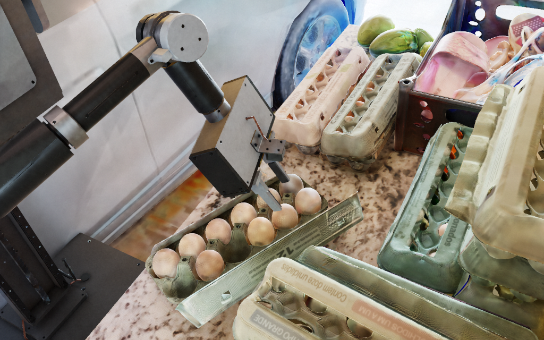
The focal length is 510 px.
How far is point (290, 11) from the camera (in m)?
2.105
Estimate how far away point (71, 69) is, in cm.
140.1
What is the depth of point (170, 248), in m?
0.798
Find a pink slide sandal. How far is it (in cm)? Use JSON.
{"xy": [452, 75], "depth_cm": 99.2}
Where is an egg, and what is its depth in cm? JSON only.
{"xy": [307, 201], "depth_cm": 81.5}
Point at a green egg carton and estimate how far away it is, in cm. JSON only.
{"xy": [374, 115], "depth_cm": 90.4}
